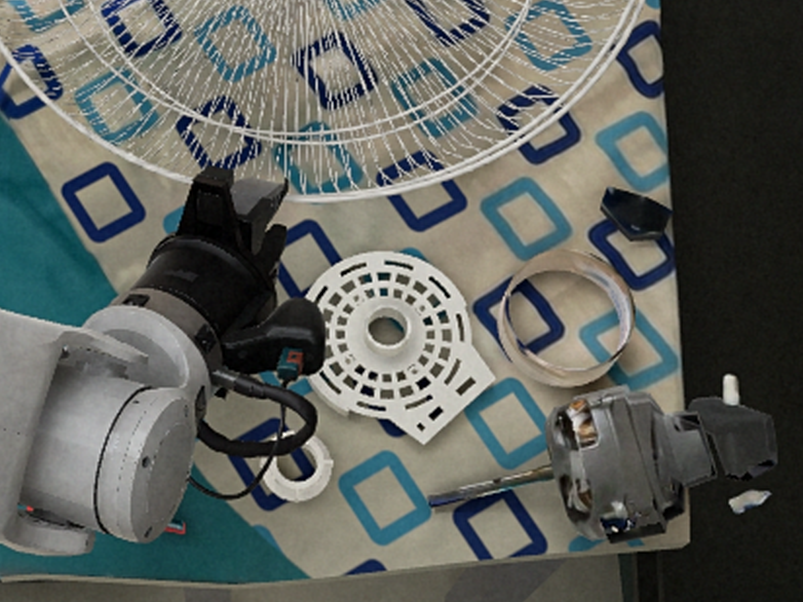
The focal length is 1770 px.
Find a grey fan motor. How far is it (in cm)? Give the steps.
Position in the image: (624, 488)
Edge pixels: (585, 393), (619, 543)
Apparent size = sqrt((619 - 585)^2 + (543 - 393)^2) = 154 px
Physical size ≈ 8.8 cm
Depth = focal length * physical size / apparent size = 1770 * 8.8 / 154 = 101.1 cm
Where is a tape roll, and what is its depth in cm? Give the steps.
Position in the image: (624, 310)
Edge pixels: (528, 373), (603, 261)
Apparent size = sqrt((603 - 528)^2 + (373 - 261)^2) = 135 px
Physical size ≈ 8.5 cm
Depth = focal length * physical size / apparent size = 1770 * 8.5 / 135 = 111.4 cm
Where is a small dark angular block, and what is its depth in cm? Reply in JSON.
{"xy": [640, 226], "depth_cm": 114.8}
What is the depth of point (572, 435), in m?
1.03
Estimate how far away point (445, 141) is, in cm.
119.1
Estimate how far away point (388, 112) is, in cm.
120.1
